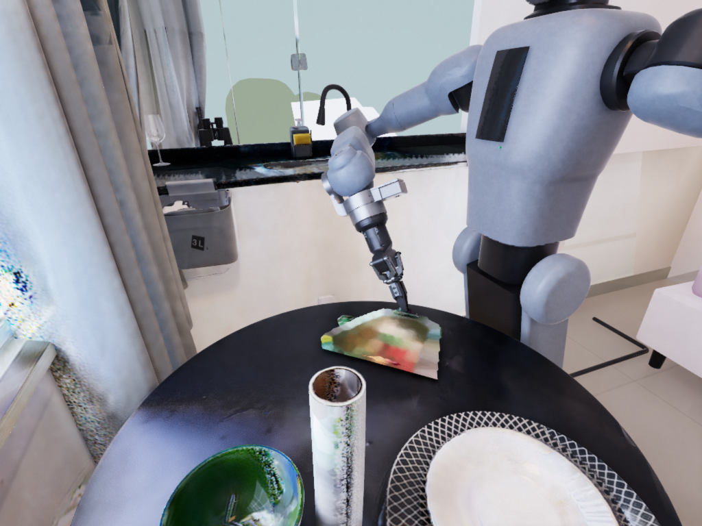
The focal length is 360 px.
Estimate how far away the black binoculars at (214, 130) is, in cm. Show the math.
True size ≈ 15.9 cm
Opposite edges: (198, 132), (229, 130)
Size in the image = √((229 - 198)² + (132 - 130)²) = 31 px
Depth = focal length × true size / size in the image = 360 × 15.9 / 31 = 184.6 cm
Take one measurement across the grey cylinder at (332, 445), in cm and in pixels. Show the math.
True size ≈ 4.8 cm
Opposite edges: (312, 445), (365, 445)
Size in the image = 365 - 312 = 53 px
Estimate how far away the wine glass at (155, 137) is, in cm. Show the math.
True size ≈ 21.4 cm
Opposite edges: (152, 114), (160, 165)
Size in the image = √((160 - 152)² + (165 - 114)²) = 52 px
Depth = focal length × true size / size in the image = 360 × 21.4 / 52 = 148.2 cm
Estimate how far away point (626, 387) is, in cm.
158.9
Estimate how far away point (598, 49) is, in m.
0.501
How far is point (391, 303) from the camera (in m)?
0.808
